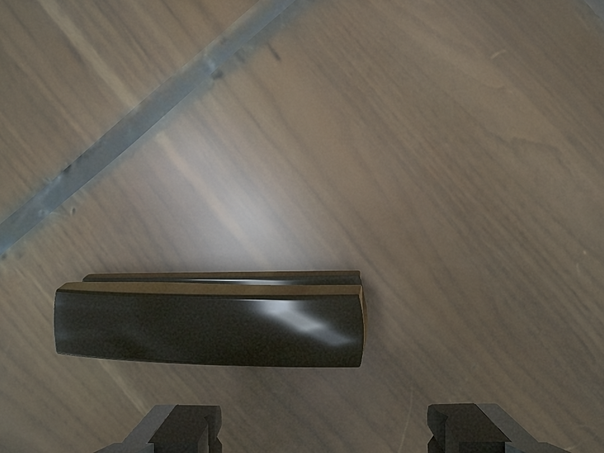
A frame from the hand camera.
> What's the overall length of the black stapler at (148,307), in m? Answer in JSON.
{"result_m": 0.144}
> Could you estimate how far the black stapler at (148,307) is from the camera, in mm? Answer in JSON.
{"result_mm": 151}
